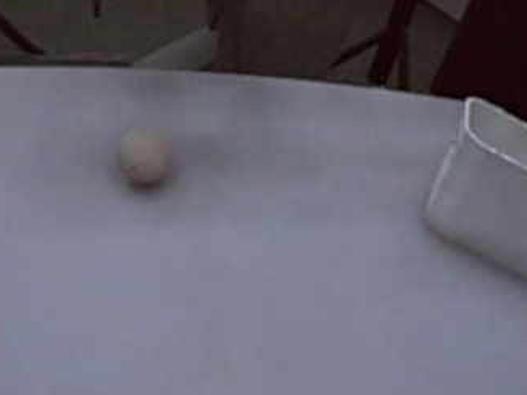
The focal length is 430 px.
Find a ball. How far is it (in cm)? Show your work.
Pixel: (149, 158)
Opposite edges: (116, 154), (170, 154)
Size in the image = 170 - 116 = 54 px
Actual size ≈ 3.9 cm
Depth = focal length · actual size / size in the image = 430 · 3.9 / 54 = 31.1 cm
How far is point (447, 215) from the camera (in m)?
0.326
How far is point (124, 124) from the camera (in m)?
0.364
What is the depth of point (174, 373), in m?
0.207
